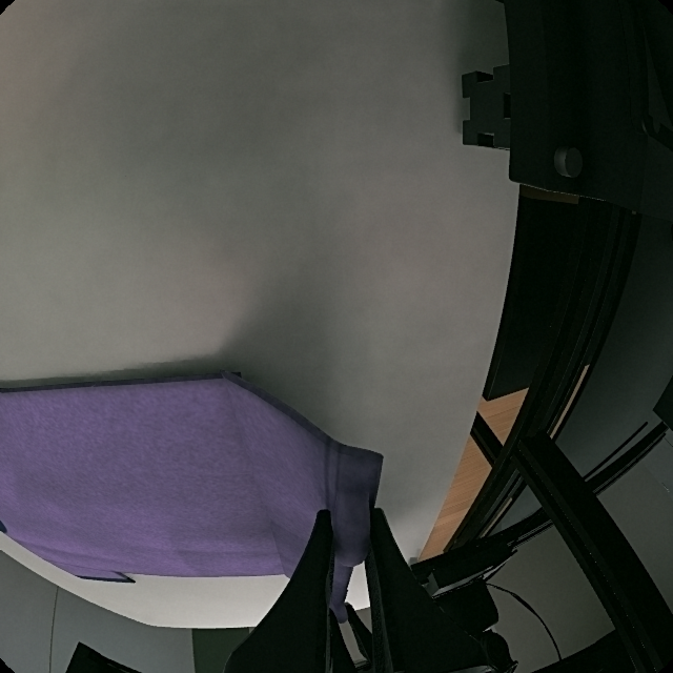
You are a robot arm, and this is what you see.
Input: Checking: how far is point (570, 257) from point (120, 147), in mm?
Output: 261
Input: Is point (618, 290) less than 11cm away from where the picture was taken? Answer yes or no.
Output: no
